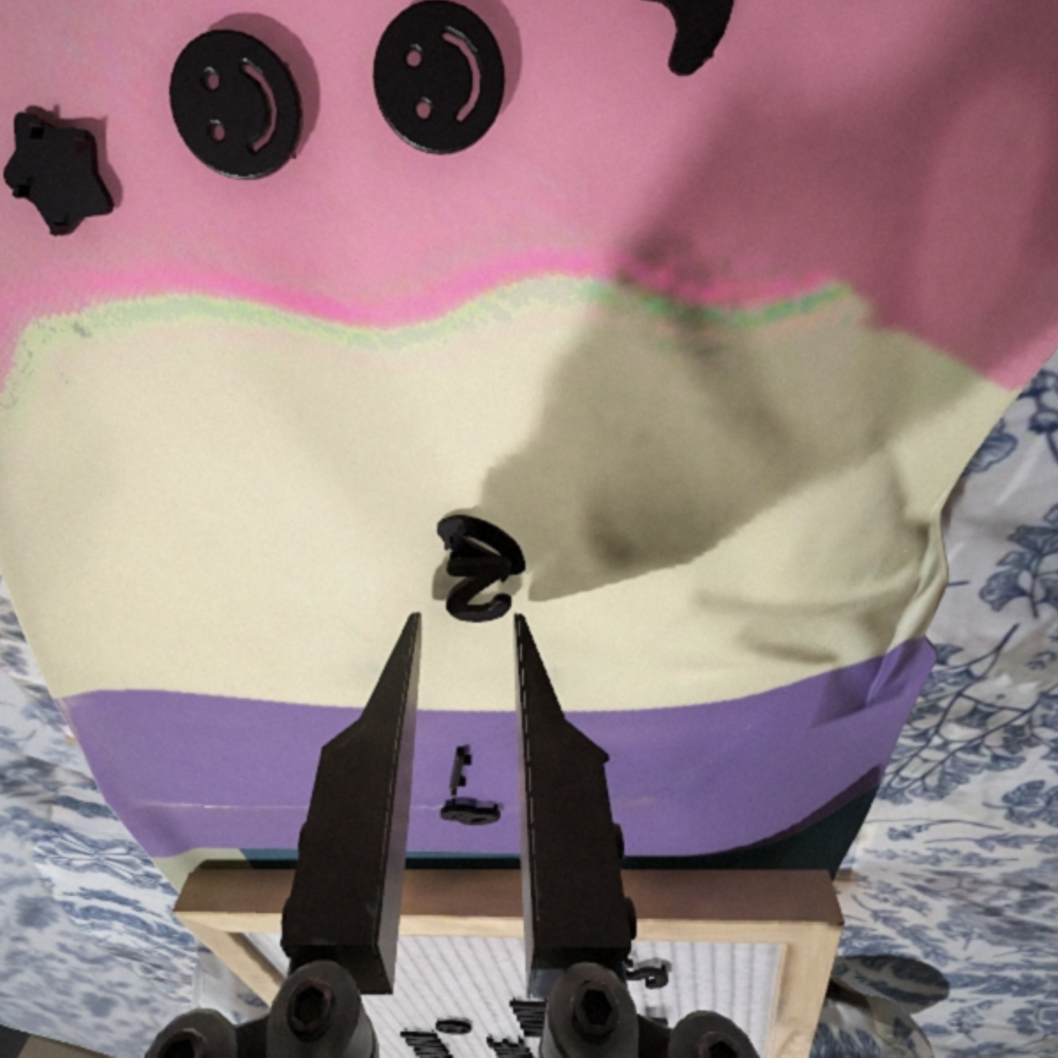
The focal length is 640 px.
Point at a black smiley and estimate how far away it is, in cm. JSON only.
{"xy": [187, 101], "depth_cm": 9.2}
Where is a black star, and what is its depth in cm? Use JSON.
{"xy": [50, 178], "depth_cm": 9.9}
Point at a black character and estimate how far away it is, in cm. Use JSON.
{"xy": [498, 568], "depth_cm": 12.1}
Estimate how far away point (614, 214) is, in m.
0.10
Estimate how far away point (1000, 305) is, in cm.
12.4
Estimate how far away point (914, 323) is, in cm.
11.9
